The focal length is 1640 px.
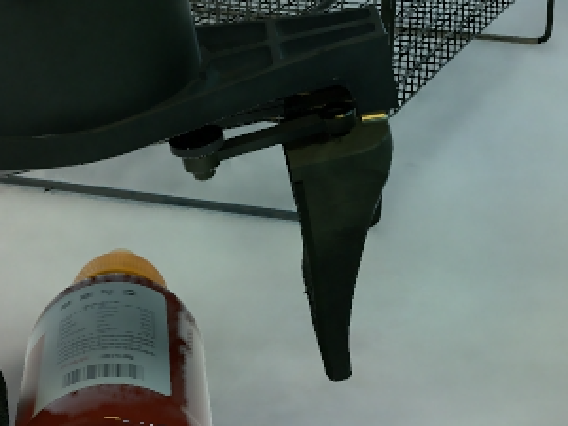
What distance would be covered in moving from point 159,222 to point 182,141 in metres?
0.275

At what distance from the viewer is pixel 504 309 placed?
0.566 m

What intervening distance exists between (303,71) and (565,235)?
0.952 feet

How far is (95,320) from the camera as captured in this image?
425mm

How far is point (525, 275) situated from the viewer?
23.52 inches

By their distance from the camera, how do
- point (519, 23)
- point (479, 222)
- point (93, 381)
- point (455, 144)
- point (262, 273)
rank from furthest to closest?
1. point (519, 23)
2. point (455, 144)
3. point (479, 222)
4. point (262, 273)
5. point (93, 381)

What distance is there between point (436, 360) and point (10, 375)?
13.4cm

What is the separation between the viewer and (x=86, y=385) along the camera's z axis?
387 mm

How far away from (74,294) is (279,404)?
0.079 m

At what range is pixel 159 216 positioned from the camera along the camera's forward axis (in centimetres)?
65.4

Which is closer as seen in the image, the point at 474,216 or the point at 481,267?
the point at 481,267

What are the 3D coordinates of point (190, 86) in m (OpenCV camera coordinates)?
(-0.021, -0.028, 0.369)

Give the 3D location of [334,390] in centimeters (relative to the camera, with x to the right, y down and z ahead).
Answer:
(1.5, 5.5, 50.2)

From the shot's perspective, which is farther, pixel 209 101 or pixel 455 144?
pixel 455 144

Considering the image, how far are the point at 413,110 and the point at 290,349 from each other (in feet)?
0.991

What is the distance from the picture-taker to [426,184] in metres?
0.699

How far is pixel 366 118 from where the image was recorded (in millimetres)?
379

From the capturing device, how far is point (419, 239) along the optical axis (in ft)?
2.076

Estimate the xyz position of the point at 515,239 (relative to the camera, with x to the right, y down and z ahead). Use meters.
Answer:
(0.090, 0.010, 0.634)

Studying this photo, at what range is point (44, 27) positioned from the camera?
1.134ft

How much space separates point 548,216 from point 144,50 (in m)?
0.335

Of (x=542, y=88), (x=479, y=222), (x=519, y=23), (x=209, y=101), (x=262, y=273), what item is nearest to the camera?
(x=209, y=101)

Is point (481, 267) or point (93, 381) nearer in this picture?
point (93, 381)
